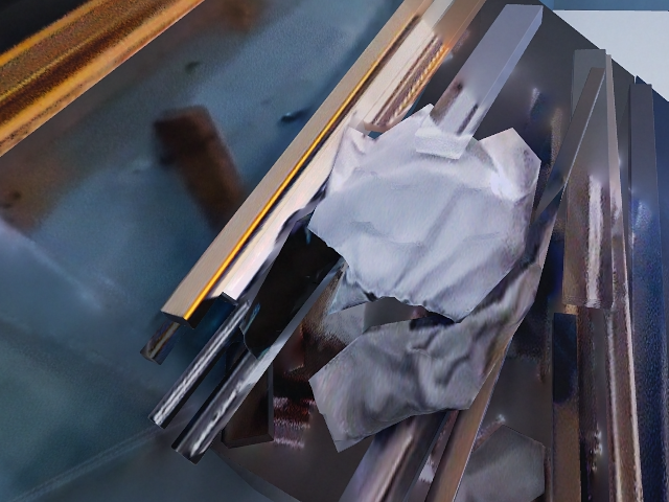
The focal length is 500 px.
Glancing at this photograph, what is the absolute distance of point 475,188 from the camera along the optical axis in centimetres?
61.5

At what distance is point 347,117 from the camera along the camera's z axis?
83.3 cm

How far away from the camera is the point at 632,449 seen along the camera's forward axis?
1.968 feet

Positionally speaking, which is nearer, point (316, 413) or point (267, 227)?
point (267, 227)

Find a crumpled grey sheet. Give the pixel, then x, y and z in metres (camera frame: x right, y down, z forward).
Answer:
[409,373], at (0.075, 0.123, 0.502)

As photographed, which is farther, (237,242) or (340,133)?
(340,133)

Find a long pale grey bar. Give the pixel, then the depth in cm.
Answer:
(440,135), 64.0 cm

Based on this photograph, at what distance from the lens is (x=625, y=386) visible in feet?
2.130

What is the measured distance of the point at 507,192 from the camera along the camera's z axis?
591 mm

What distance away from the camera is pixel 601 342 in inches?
38.28

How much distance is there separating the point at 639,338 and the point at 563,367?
0.185 metres

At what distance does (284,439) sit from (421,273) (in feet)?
1.600

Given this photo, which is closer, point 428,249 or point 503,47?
point 428,249

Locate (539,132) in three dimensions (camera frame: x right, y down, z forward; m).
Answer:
(0.517, -0.299, 1.263)

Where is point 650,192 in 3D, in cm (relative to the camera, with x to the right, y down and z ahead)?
(59.8, -11.0, 94.9)

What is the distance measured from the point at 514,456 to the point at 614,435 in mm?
125

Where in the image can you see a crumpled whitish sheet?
(446, 260)

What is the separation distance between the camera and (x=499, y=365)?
513mm

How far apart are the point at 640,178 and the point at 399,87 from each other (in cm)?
51.9

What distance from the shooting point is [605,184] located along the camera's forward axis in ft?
2.591

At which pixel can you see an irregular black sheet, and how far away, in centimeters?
(298, 275), 63.9 centimeters
